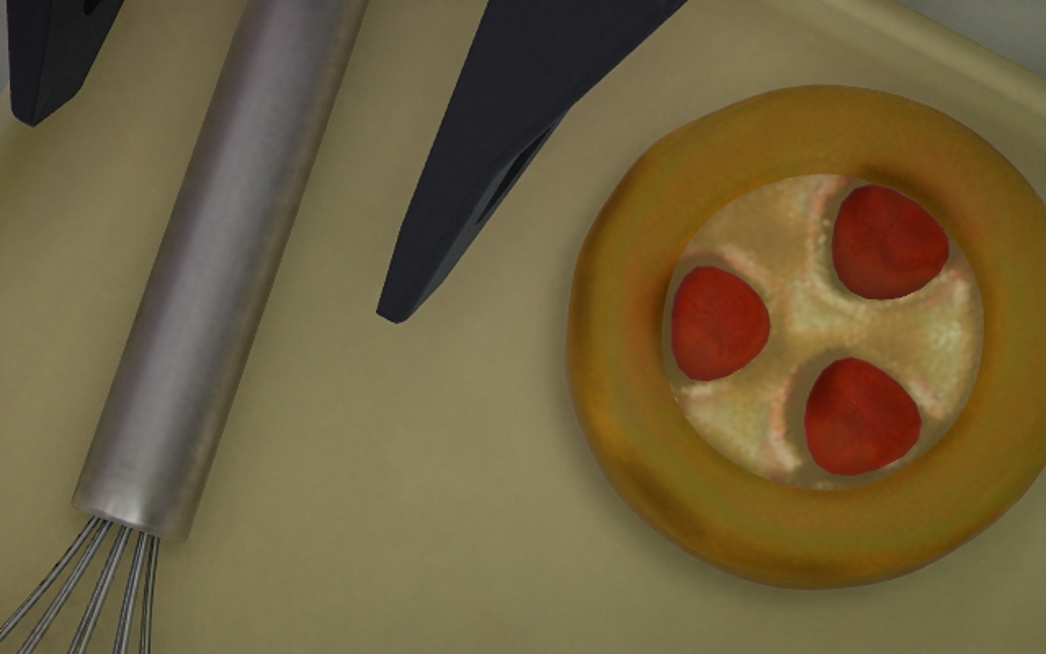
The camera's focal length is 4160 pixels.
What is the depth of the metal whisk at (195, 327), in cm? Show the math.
Actual size ≈ 1.8 cm
Edge pixels: (139, 306), (251, 349)
Size in the image = sqrt((251 - 139)^2 + (349 - 306)^2) = 120 px
Distance = focal length * actual size / size in the image = 4160 * 1.8 / 120 = 62.4 cm
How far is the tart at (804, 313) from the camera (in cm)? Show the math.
Actual size ≈ 7.3 cm
Edge pixels: (804, 85), (804, 590)
Size in the image = 590 - 85 = 505 px
Distance = focal length * actual size / size in the image = 4160 * 7.3 / 505 = 60.1 cm
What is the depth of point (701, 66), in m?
0.627
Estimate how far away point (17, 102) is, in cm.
51.0
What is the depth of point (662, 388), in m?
0.594
